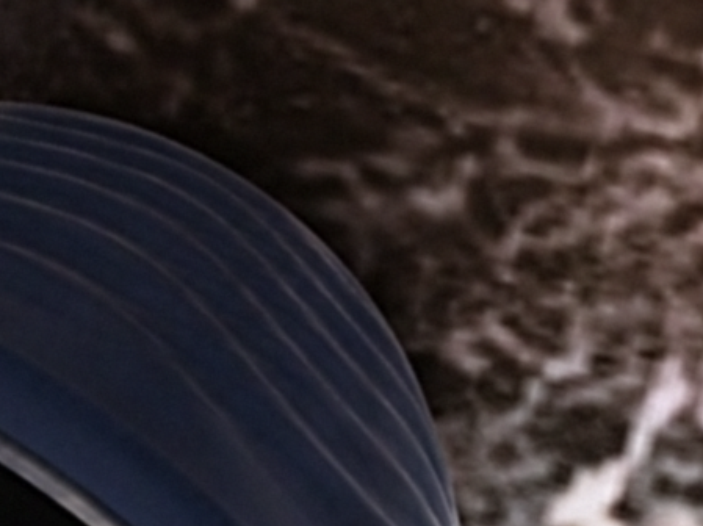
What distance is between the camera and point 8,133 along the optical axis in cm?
10.6

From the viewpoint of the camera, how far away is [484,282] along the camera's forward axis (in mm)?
142

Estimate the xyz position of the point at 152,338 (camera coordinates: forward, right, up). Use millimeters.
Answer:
(71, -9, -3)

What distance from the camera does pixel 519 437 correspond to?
14.4cm

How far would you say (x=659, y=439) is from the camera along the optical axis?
0.143 metres

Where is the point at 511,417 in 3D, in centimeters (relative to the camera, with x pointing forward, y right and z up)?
(14.4, 1.5, -1.5)

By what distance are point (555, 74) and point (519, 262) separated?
0.018 metres

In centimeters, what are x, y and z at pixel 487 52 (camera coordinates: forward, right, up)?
(13.7, 1.3, 1.9)

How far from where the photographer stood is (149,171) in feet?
0.368

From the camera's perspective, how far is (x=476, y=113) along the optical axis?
138 mm

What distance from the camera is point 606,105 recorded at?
5.41 inches

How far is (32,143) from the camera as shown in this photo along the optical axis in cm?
10.0

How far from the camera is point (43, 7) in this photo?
0.139 m
